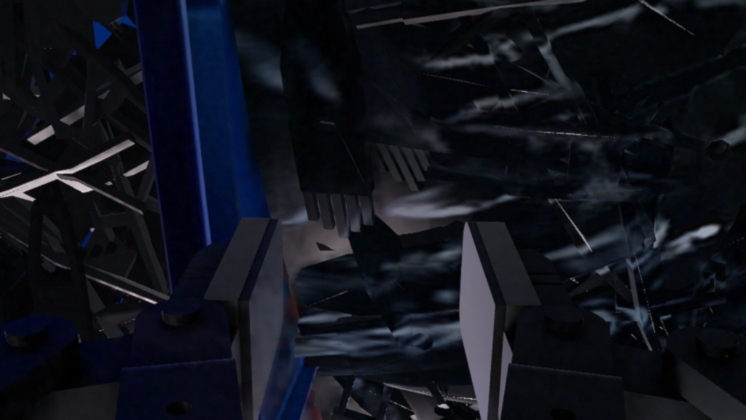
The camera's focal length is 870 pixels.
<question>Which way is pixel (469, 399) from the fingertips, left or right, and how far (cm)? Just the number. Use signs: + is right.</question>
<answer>3.4</answer>
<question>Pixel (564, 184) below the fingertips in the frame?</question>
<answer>no</answer>
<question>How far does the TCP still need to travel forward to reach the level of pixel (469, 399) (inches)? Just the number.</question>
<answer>5.1</answer>
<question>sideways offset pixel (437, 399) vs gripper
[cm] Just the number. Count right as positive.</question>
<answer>2.3</answer>
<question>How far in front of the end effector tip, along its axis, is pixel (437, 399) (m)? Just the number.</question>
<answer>0.132</answer>
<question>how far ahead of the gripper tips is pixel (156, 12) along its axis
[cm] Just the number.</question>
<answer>5.1</answer>
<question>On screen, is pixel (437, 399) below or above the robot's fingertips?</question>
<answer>below</answer>
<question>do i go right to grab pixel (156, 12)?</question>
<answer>no</answer>
